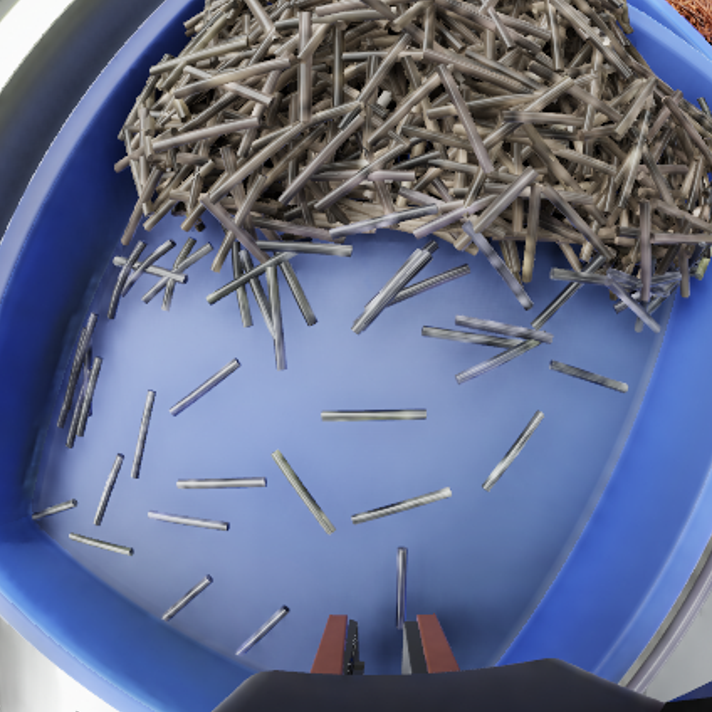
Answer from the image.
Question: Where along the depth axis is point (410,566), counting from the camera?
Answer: 9.0 centimeters

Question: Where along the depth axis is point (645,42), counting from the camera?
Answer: 7.0 centimeters

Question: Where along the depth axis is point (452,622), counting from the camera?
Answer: 8.9 centimeters

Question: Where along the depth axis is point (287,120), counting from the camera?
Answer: 7.6 centimeters

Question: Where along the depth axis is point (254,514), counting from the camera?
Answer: 9.3 centimeters

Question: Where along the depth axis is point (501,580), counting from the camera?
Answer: 8.9 centimeters

